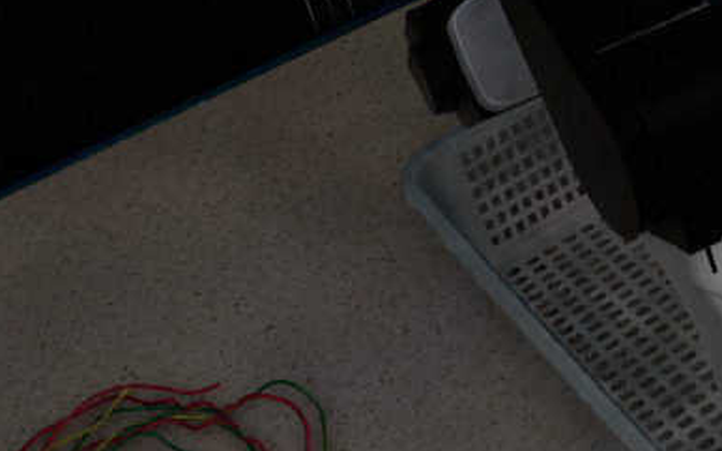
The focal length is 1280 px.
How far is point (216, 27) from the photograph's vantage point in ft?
3.677

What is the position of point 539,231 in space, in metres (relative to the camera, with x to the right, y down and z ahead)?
(0.127, 0.004, 0.903)

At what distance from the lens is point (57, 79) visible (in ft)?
3.572

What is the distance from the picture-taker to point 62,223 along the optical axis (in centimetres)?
105.9

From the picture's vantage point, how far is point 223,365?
905 mm

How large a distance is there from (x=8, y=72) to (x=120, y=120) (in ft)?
0.368

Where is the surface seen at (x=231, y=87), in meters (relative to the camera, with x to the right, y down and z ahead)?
(-0.116, -0.123, 1.138)

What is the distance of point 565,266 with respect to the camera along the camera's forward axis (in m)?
0.889

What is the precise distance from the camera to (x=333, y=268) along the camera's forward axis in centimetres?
94.4

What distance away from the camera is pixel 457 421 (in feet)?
2.694

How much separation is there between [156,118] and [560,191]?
404mm

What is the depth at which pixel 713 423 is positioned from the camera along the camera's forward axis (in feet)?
2.534

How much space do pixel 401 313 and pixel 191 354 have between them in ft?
0.507

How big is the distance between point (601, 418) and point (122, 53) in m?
0.597

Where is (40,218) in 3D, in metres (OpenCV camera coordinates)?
(-0.268, -0.006, 1.072)

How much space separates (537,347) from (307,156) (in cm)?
38.0

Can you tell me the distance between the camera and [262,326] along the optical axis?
92.2 centimetres

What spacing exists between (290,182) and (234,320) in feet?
0.467
